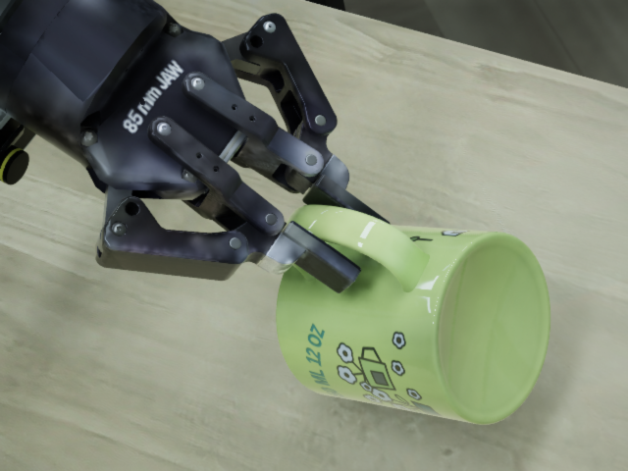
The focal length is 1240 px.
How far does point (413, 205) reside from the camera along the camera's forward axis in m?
0.699

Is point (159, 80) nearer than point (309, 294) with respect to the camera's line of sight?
Yes

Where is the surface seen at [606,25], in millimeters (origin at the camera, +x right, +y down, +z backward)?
(400, -287, -1687)

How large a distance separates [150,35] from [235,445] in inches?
9.08

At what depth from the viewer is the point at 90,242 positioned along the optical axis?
721mm

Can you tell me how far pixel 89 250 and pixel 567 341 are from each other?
0.910ft

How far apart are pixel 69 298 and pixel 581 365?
0.938ft

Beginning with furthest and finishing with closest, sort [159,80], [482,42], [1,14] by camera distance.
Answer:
1. [482,42]
2. [159,80]
3. [1,14]

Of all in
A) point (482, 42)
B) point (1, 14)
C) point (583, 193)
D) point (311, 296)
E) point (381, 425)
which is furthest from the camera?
point (482, 42)

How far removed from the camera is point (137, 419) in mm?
648

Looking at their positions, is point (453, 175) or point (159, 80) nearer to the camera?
point (159, 80)

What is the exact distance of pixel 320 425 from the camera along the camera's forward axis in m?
0.629

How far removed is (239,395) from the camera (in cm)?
64.6

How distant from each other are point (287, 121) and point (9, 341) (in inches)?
9.39

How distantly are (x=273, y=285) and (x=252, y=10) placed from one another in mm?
218

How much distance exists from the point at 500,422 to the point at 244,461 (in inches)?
5.12

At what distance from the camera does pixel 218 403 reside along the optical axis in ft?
2.119

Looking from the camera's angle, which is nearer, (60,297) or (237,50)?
(237,50)

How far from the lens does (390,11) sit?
1.768 metres

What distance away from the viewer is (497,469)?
1.968 feet

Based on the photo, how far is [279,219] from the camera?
20.08 inches

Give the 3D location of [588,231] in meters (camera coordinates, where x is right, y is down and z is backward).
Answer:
(0.149, -0.002, -0.670)

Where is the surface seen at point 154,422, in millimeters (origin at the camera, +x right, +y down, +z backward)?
(-83, 98, -645)
